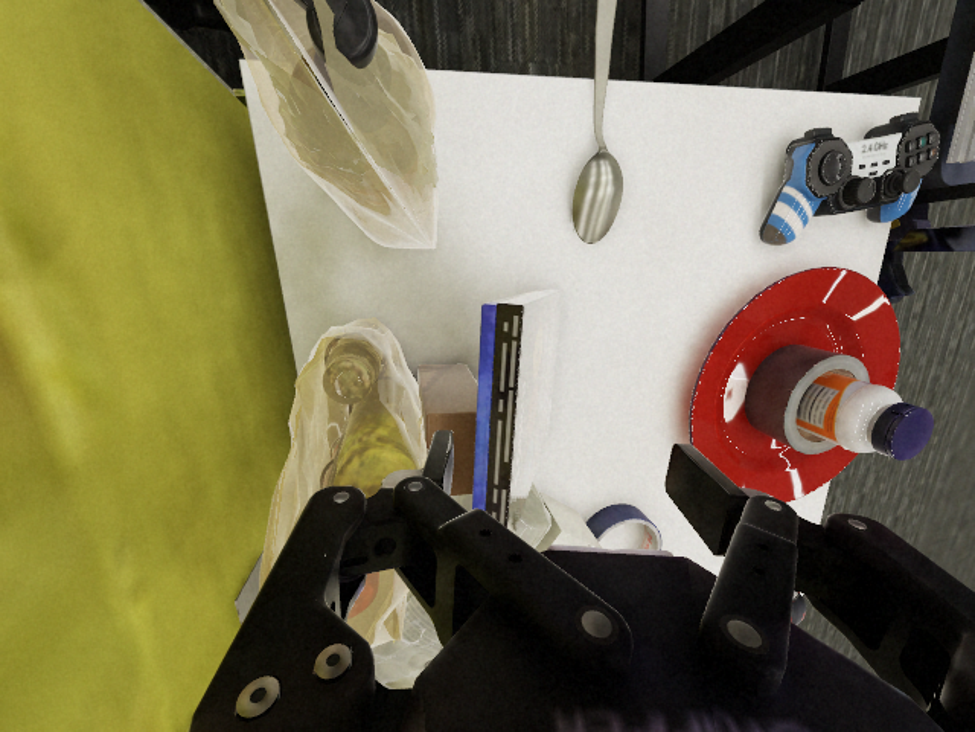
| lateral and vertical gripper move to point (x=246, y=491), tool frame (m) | 0.19 left, 0.07 down |
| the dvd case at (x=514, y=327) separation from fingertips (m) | 0.05 |
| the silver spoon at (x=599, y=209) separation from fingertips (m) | 0.22 |
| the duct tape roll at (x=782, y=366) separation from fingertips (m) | 0.34 |
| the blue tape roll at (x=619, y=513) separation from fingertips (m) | 0.28 |
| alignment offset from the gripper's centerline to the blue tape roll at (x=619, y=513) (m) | 0.11 right, 0.18 down |
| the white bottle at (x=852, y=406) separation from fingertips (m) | 0.33 |
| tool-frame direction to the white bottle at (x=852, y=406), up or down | down |
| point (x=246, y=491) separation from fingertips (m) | 0.21 |
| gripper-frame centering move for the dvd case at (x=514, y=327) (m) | 0.02 left, 0.05 up |
